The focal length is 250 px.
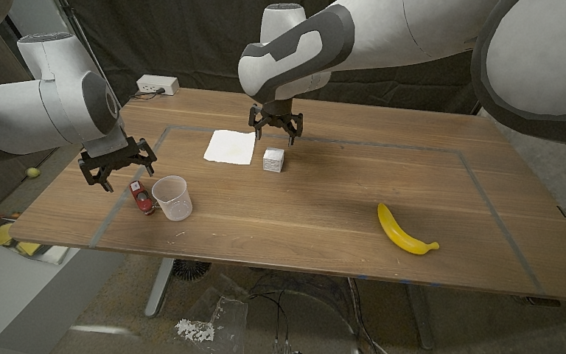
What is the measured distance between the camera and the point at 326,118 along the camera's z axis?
988 millimetres

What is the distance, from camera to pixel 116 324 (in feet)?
4.02

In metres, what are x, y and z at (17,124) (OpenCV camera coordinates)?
(-0.346, -0.069, 0.326)

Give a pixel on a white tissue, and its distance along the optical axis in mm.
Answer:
[235,144], 851 mm

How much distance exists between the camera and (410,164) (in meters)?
0.84

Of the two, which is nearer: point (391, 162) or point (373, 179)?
point (373, 179)

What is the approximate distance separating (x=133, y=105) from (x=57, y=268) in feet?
2.57

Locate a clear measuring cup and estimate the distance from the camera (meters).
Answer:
(169,186), 0.635 meters

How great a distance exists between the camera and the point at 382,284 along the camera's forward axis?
1433mm

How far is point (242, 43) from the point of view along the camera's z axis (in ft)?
3.03

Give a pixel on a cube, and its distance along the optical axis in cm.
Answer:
(271, 159), 74.3 cm

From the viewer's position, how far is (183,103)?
3.278 ft

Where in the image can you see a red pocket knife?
(149, 209)

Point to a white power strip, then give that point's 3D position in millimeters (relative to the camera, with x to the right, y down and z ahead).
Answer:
[163,86], at (-479, -361, 1002)

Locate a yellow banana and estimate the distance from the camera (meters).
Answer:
(390, 229), 0.627 meters

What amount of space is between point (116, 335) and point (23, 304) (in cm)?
40.2

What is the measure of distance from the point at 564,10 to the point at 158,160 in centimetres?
84.6

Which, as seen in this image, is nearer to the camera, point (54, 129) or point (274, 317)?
point (54, 129)

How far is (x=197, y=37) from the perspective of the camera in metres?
0.91

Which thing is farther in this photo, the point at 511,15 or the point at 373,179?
the point at 373,179

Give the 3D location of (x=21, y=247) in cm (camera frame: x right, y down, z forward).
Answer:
(-116.6, 31.3, 111.6)

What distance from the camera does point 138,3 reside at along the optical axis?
84.5cm

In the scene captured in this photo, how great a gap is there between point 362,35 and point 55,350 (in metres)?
1.71
